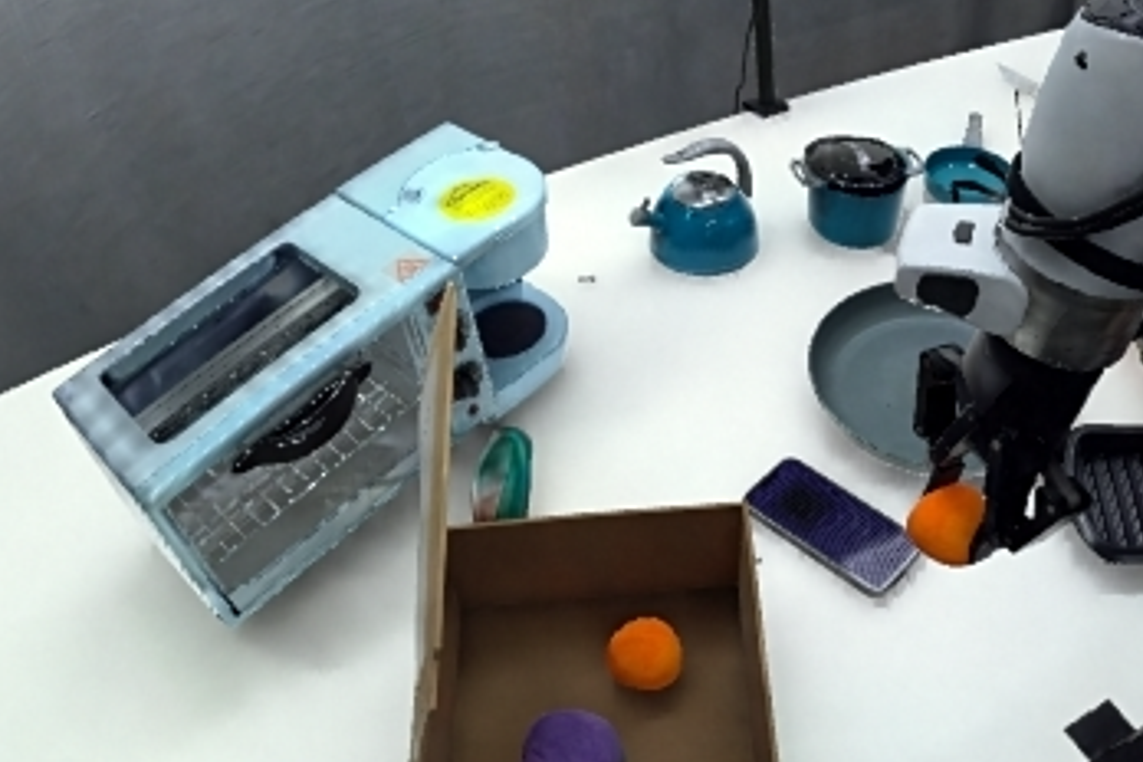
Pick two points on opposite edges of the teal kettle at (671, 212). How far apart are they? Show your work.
True span ~ 13.2 cm
Edges: (627, 219), (748, 202)
Apparent span = sqrt((748 - 627)**2 + (219 - 202)**2) = 122 px
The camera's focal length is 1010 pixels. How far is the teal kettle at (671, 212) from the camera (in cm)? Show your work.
Distance from the camera = focal length * true span / apparent span = 1010 * 13.2 / 122 = 109.3 cm
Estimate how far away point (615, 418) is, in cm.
94.8
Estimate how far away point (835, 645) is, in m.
0.77
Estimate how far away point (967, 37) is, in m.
2.08
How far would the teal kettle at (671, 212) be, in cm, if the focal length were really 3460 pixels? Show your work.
Distance from the camera = focal length * true span / apparent span = 3460 * 13.2 / 122 = 374.4 cm
